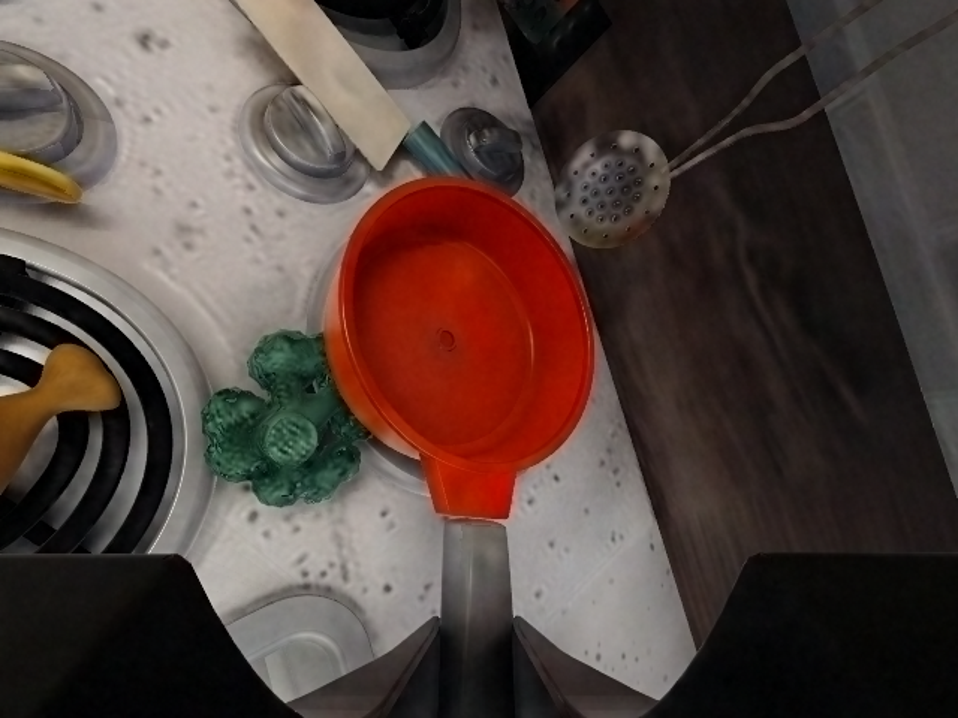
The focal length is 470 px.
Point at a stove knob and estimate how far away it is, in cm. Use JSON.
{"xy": [315, 157], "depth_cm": 19.2}
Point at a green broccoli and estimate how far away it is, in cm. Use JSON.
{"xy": [252, 428], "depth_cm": 14.2}
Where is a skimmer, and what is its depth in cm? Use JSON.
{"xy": [662, 169], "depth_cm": 17.6}
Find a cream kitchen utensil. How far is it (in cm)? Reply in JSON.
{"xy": [291, 29], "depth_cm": 19.3}
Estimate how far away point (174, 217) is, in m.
0.17
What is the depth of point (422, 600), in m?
0.19
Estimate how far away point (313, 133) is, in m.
0.19
